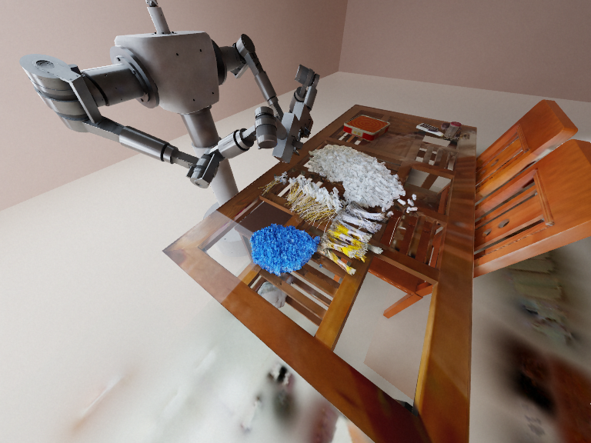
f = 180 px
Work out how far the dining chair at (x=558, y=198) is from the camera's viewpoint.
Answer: 0.488 m
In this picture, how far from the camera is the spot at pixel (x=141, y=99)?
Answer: 0.668 m
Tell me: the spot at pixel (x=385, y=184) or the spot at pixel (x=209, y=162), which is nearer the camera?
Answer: the spot at pixel (x=209, y=162)
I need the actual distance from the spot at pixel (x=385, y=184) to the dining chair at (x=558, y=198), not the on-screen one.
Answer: 0.474 m
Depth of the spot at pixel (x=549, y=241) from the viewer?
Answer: 0.455 m
